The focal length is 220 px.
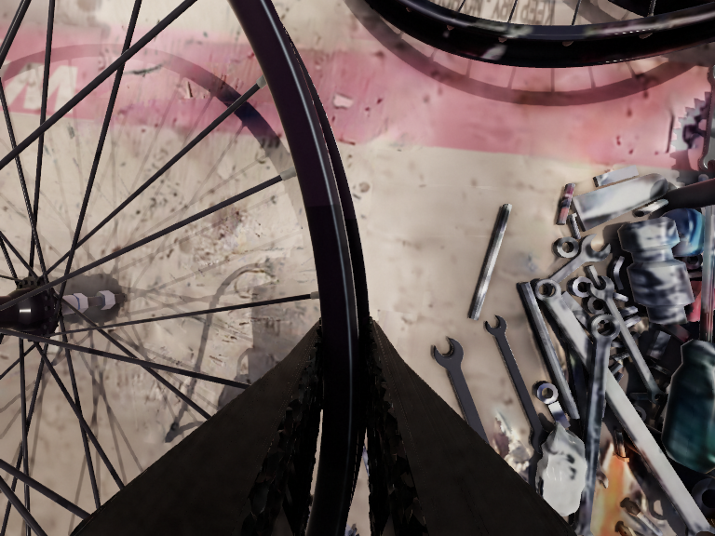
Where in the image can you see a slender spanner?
(605, 295)

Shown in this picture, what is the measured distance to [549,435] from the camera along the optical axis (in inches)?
8.19

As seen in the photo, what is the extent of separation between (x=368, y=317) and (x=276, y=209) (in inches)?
7.41

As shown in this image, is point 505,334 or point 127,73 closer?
point 505,334

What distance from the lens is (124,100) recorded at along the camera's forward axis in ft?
0.797

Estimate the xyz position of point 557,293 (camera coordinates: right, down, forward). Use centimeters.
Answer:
(19.4, 2.5, 21.0)

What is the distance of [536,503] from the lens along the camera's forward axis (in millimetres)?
30

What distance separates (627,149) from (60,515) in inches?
28.04

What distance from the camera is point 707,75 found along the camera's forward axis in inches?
8.76

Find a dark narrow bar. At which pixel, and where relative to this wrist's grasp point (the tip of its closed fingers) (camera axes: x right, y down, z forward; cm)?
[573,364], offset (21.9, 6.7, 11.3)

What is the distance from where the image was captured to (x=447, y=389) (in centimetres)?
22.2

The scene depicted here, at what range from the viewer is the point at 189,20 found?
0.243 metres

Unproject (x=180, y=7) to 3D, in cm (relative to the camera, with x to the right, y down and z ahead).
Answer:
(-7.6, -11.1, 9.2)

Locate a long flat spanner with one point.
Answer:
(649,456)

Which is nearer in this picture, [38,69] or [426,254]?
[426,254]

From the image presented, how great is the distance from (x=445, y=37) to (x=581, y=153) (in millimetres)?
180

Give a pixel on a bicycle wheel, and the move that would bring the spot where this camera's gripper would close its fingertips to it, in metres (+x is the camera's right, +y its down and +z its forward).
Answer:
(298, 110), offset (-0.015, -0.081, -0.029)

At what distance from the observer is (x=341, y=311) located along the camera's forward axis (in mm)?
72

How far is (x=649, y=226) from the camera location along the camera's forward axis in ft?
0.631

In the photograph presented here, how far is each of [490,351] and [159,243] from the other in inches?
14.59
